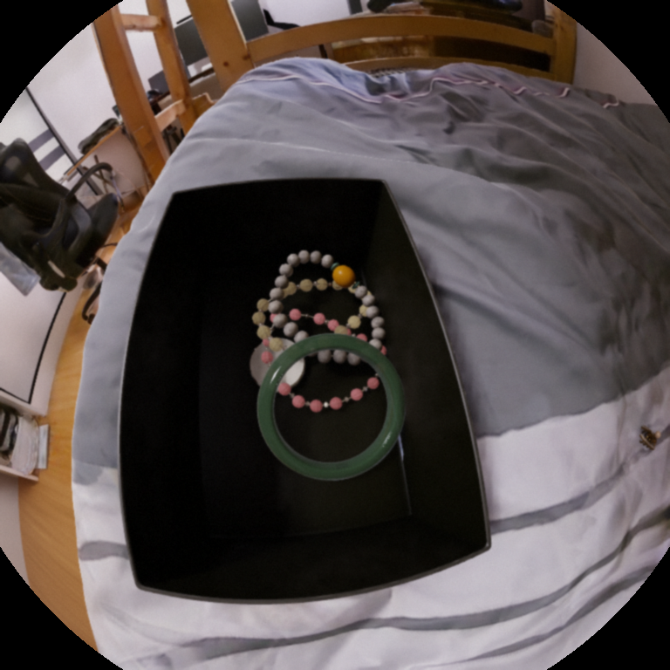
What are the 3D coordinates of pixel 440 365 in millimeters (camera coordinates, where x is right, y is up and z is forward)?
(41, -12, 99)

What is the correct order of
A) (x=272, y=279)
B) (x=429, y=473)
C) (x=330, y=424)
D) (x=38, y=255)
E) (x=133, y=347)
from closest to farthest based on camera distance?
(x=133, y=347) < (x=429, y=473) < (x=330, y=424) < (x=272, y=279) < (x=38, y=255)

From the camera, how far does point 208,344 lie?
6.12 inches

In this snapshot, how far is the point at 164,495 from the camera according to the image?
83mm

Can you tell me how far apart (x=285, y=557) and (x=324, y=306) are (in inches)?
5.64

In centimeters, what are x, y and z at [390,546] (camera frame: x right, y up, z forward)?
(2.3, -8.6, 8.7)

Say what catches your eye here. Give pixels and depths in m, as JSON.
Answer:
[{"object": "green bangle", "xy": [369, 355], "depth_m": 0.132}, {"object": "grey bead bracelet", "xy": [339, 275], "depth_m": 0.157}, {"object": "pink bead bracelet", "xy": [282, 389], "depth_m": 0.138}, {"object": "black office chair", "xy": [66, 224], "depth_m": 0.675}, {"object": "yellow bead bracelet", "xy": [263, 305], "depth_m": 0.156}]

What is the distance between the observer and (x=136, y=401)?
8.0cm

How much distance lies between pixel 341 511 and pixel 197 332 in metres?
0.134

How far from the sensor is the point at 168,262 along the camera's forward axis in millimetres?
117

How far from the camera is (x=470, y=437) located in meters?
0.080

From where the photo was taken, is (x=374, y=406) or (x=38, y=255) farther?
(x=38, y=255)

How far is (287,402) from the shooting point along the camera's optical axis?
5.76 inches

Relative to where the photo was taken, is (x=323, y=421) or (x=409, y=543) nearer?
(x=409, y=543)

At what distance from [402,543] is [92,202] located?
4.949 ft

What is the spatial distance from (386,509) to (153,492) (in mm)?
114

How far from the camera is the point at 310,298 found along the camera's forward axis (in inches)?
6.97

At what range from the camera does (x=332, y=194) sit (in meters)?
0.141
